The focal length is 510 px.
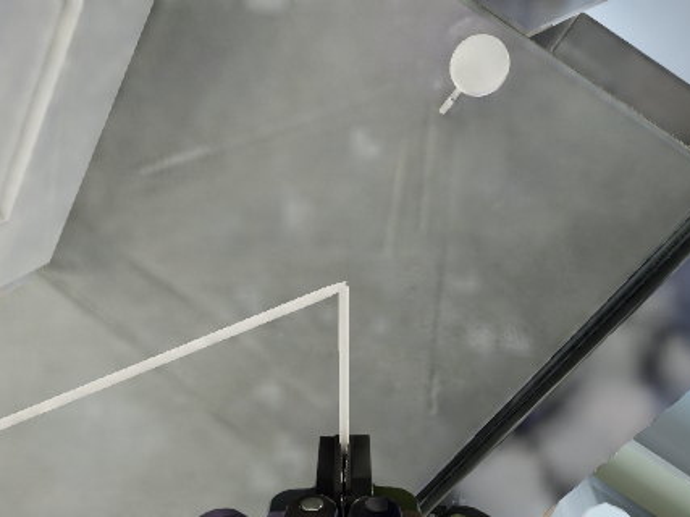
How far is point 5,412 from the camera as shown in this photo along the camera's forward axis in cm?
46.9

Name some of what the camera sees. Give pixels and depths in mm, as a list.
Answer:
- white hook [472, 65]: 279 mm

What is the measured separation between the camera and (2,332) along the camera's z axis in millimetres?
435

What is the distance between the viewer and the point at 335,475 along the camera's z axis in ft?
0.43

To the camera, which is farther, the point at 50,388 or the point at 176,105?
the point at 50,388

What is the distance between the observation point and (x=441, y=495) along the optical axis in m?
0.41

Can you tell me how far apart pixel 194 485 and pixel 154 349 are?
0.14 metres

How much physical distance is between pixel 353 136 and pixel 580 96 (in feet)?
0.44

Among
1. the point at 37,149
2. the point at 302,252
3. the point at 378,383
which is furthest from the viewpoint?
the point at 378,383

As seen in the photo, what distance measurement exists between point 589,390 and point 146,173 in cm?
34.1

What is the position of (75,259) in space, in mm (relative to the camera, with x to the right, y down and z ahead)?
(-209, 1, 393)

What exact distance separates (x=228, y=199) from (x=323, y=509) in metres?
0.27

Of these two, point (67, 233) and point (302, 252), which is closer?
point (302, 252)

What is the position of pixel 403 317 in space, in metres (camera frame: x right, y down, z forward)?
(0.041, 0.041, 0.353)

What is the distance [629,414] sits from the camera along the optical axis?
0.34 metres

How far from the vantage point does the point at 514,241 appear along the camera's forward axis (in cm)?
31.9

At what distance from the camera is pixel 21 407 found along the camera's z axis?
1.517 ft

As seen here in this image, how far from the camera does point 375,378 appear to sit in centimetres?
37.4
